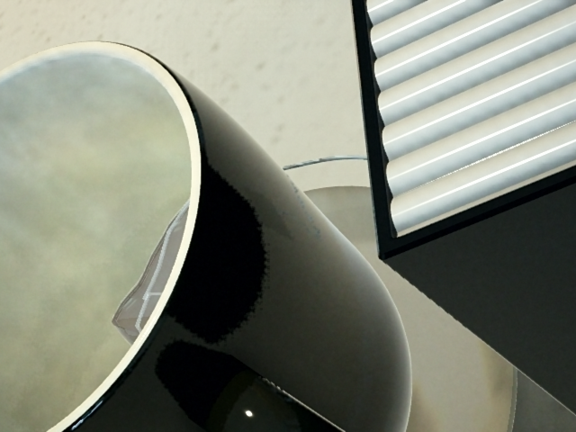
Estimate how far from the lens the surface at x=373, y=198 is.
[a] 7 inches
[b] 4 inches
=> a
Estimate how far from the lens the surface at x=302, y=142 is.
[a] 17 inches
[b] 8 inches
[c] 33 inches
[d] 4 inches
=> a
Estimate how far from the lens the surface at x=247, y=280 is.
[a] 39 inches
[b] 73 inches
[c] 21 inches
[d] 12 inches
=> d
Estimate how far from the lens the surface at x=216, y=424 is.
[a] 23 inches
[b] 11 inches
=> b
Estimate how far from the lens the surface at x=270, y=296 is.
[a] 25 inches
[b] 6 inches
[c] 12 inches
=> c
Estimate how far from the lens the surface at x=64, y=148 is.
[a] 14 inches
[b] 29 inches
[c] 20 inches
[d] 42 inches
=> a
